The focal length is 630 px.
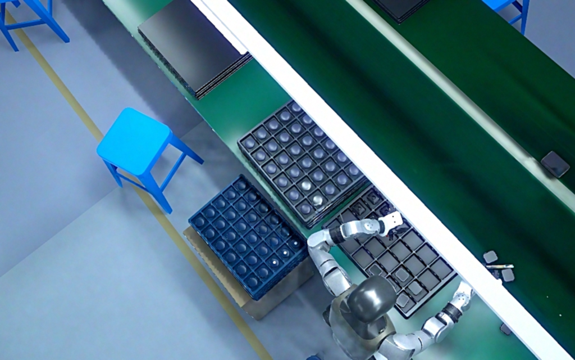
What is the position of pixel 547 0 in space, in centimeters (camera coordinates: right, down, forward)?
(144.0, -99.3, 347.9)

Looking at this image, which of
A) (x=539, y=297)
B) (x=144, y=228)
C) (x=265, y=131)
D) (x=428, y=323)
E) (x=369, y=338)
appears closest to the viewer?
(x=369, y=338)

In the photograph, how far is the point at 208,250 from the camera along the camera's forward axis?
2.75m

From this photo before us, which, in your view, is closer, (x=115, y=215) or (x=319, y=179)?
(x=319, y=179)

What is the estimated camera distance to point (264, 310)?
9.808 feet

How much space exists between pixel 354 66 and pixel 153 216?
137.4cm

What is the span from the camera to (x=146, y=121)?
3.00 metres

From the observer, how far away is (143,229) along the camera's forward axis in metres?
3.30

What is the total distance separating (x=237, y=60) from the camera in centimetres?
263.2

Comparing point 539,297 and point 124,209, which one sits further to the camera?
point 124,209

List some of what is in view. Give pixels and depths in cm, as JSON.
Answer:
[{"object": "blue tray", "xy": [275, 253], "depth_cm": 259.7}]

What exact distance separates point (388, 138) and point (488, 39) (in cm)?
60.4

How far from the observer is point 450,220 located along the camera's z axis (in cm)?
236.7

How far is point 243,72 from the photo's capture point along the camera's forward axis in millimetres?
2684

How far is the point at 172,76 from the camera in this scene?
2.72 metres

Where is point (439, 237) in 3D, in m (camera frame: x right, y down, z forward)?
(0.349, 0.132, 1.441)

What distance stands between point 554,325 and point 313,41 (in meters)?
1.46

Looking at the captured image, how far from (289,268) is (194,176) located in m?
0.98
